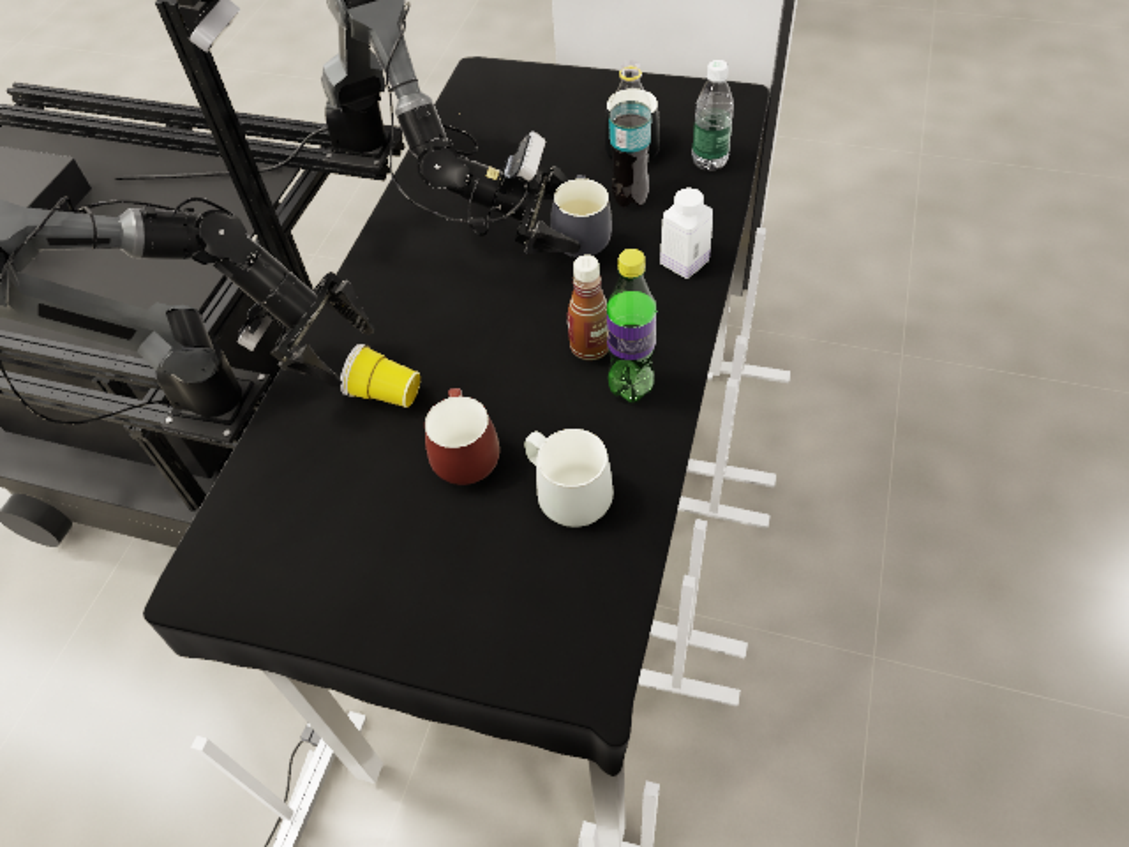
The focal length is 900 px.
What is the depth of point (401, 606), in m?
1.065
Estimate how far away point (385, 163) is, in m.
1.635
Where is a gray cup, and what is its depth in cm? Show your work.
Pixel: (593, 224)
Endpoints: (550, 219), (610, 212)
Size in pixels = √((610 - 550)² + (219 - 212)²) = 60 px
Real size ≈ 8.8 cm
Depth = focal length · real size / size in pixels = 900 · 8.8 / 60 = 132.0 cm
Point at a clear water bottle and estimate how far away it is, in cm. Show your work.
Pixel: (717, 145)
Endpoints: (709, 170), (716, 81)
Size in pixels = √((716 - 709)² + (170 - 81)²) = 89 px
Real size ≈ 14.9 cm
Depth = focal length · real size / size in pixels = 900 · 14.9 / 89 = 150.7 cm
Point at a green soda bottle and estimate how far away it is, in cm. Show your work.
Pixel: (627, 299)
Endpoints: (606, 334), (655, 334)
Size in pixels = 655 - 606 = 49 px
Real size ≈ 6.1 cm
Depth = focal length · real size / size in pixels = 900 · 6.1 / 49 = 112.0 cm
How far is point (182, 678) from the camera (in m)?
1.819
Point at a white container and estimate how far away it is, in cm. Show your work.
Pixel: (685, 249)
Endpoints: (661, 238), (710, 241)
Size in pixels = √((710 - 661)² + (241 - 238)²) = 49 px
Real size ≈ 7.3 cm
Depth = focal length · real size / size in pixels = 900 · 7.3 / 49 = 134.1 cm
